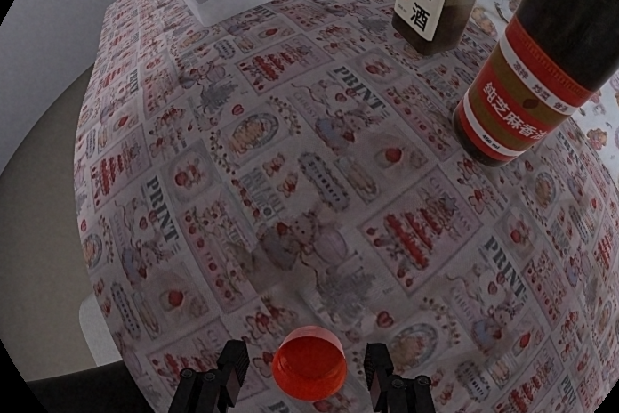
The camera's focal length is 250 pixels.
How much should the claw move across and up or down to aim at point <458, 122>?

right by 11.0 centimeters; up by 11.8 centimeters

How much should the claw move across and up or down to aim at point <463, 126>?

right by 11.0 centimeters; up by 11.4 centimeters

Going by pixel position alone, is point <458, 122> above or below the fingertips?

above

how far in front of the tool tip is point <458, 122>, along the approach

7.8 centimeters

